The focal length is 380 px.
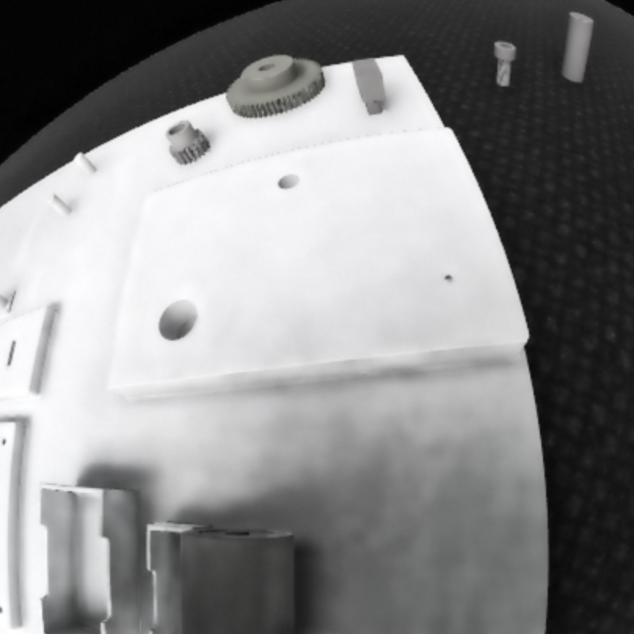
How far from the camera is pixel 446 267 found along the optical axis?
120 mm

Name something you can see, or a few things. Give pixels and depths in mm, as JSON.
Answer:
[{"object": "large grey gear", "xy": [272, 82], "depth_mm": 198}, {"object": "small grey gear", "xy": [182, 154], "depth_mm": 198}, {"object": "grey peg", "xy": [568, 68], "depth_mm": 183}]

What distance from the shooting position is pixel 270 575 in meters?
0.079

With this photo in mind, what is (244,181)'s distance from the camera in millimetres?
162

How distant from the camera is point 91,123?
30.8cm

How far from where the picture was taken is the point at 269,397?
0.128 meters

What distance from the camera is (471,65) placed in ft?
0.690

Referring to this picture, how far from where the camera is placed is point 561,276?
132 millimetres

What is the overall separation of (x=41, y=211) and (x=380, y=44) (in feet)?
0.949

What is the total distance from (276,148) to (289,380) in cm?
12.8

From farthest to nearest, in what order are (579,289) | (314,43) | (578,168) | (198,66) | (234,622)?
(198,66) → (314,43) → (578,168) → (579,289) → (234,622)

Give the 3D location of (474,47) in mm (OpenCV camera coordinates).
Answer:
(119, -206, 222)

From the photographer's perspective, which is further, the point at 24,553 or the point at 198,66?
the point at 198,66

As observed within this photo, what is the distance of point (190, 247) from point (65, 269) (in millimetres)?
106

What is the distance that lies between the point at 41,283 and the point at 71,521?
151 mm

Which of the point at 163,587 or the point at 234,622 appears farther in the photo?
the point at 163,587

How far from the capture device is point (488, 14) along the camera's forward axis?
0.253 meters

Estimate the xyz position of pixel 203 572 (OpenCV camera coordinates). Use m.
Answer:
(-0.028, 0.062, 0.076)
